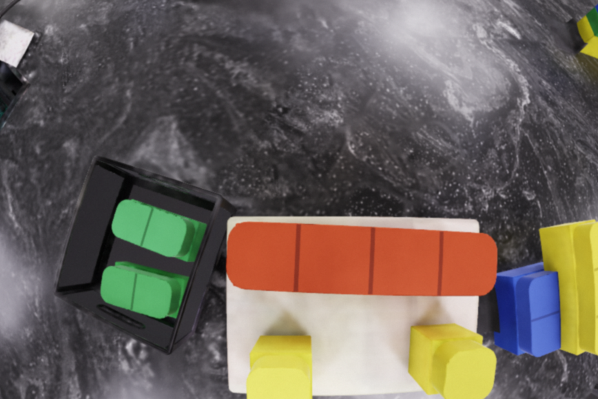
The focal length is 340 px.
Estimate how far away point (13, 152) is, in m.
0.268
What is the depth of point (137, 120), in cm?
26.4
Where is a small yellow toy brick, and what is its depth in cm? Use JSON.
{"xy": [266, 393], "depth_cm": 13.9}
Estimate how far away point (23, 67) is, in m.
0.273
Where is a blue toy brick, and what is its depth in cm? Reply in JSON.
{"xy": [525, 301], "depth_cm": 20.2}
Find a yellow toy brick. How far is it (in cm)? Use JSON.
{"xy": [588, 300], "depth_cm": 16.4}
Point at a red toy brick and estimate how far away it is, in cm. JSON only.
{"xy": [364, 264], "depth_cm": 14.1}
